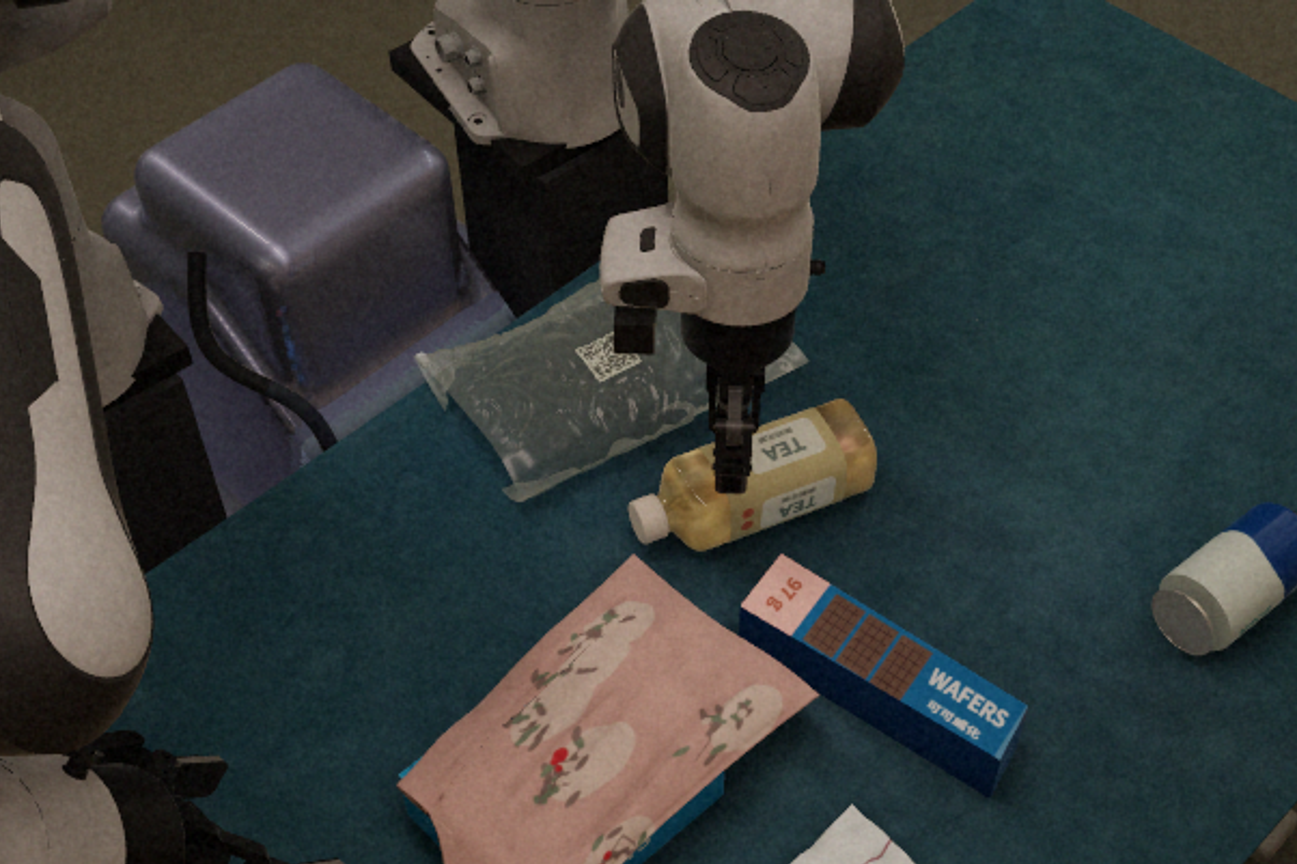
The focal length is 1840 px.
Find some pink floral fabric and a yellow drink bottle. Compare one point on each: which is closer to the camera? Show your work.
Pink floral fabric: pixel (507, 809), depth ≈ 113.8 cm
Yellow drink bottle: pixel (787, 488), depth ≈ 134.6 cm
Compare the depths: 113.8 < 134.6
Closer to the camera: pink floral fabric
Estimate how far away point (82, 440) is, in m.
0.718
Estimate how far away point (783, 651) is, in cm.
129.2
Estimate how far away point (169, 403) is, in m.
1.471
